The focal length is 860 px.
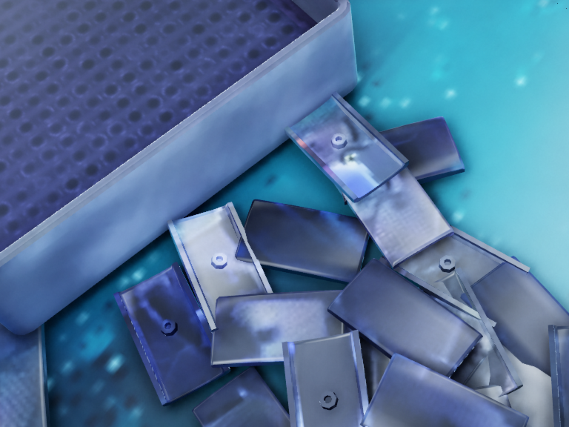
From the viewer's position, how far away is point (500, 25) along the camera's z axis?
0.210 metres

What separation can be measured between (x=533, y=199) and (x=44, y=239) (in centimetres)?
10.4

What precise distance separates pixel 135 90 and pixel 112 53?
13mm

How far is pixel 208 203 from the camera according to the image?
7.83 inches

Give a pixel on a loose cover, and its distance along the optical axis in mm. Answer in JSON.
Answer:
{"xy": [290, 239], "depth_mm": 188}

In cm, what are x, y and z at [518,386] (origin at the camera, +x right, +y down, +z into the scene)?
(4.5, 3.3, 16.4)

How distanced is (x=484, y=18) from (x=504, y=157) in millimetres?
40

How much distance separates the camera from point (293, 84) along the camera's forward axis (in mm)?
186

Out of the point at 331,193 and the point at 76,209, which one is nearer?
the point at 76,209

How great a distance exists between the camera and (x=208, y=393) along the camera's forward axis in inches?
7.04

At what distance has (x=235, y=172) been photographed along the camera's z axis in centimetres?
19.5

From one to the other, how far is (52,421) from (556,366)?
10.3 cm

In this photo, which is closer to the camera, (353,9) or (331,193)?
(331,193)

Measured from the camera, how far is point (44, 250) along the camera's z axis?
16.9 cm

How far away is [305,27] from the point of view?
0.644 feet

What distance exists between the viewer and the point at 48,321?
0.191m

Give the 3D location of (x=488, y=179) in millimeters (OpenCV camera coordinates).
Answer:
(46, -8, 192)

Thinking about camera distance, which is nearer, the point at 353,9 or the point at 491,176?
the point at 491,176
